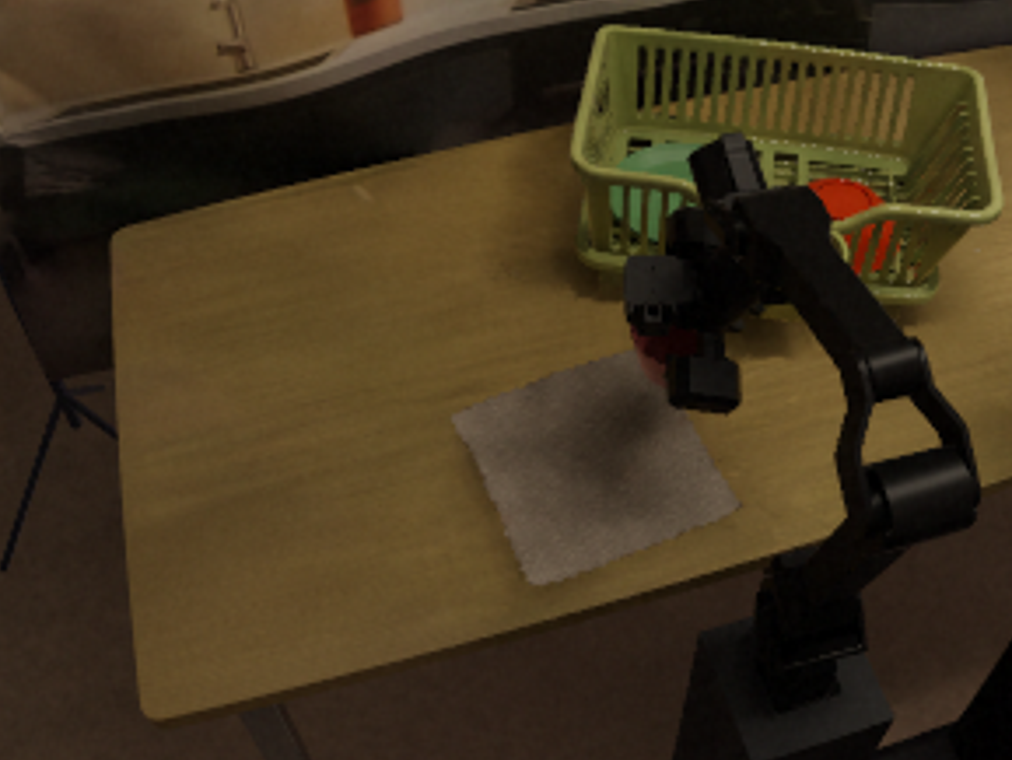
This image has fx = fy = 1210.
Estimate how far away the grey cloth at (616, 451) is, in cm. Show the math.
Actual size ≈ 22.2 cm
Endpoints: (497, 508), (689, 417)
Size in the image = √((689 − 497)² + (508 − 417)²) = 212 px
Distance = focal length × actual size / size in the image = 1210 × 22.2 / 212 = 126.7 cm
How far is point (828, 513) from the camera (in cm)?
116.7
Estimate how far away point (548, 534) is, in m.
1.16
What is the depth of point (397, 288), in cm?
137.3
